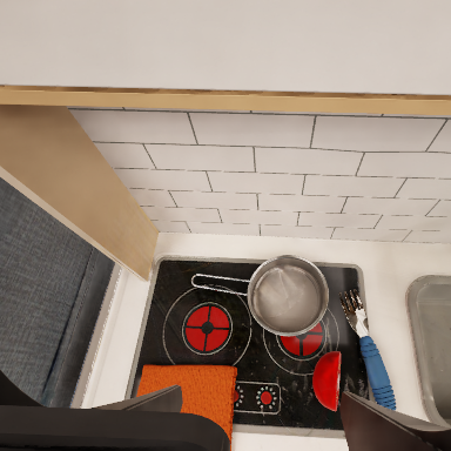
(1) Which horizontal and vertical shift centers the end effector on the blue handled utensil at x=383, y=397 (cm)? Leave out the unit. Count right and down as positive.
Solution: [12.5, 16.7]
(2) Which horizontal and vertical shift centers the end effector on the point at x=338, y=450 (cm)? Leave out the unit. Use signs: + is right and down.
Solution: [7.5, 21.0]
(3) Which horizontal and vertical shift centers the end effector on the point at x=40, y=132 (cm)? Leave out the unit. Count right and down as positive.
Solution: [-16.0, -10.9]
(4) How far do I need to slide sideways to line up with the silver metal pot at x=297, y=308 (cm)? Leave out the unit. Count right as positive.
Solution: 3.6
